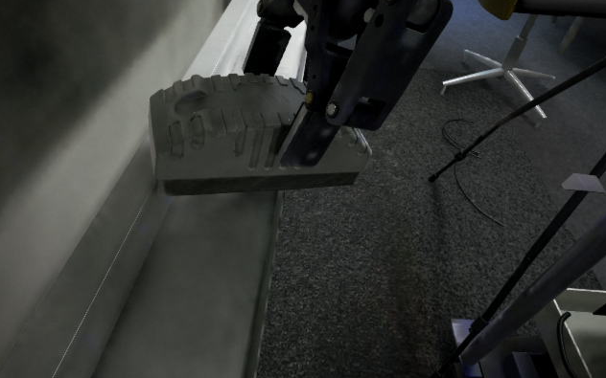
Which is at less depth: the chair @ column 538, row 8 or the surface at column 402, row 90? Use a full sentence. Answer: Comparing how far the chair @ column 538, row 8 and the surface at column 402, row 90 are from the camera, the nearer is the surface at column 402, row 90.
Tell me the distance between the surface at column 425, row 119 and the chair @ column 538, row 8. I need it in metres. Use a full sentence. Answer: Measured point to point, the surface at column 425, row 119 and the chair @ column 538, row 8 are 0.541 m apart.
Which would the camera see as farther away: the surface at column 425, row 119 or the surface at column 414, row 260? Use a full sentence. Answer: Depth comparison of the surface at column 425, row 119 and the surface at column 414, row 260: the farther is the surface at column 425, row 119.
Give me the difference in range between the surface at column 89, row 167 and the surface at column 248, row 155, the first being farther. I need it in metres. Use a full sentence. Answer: How much farther the surface at column 89, row 167 is than the surface at column 248, row 155 from the camera: 0.451 m.
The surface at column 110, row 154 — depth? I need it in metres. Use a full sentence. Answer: The distance from the camera to the surface at column 110, row 154 comes out to 0.727 m.
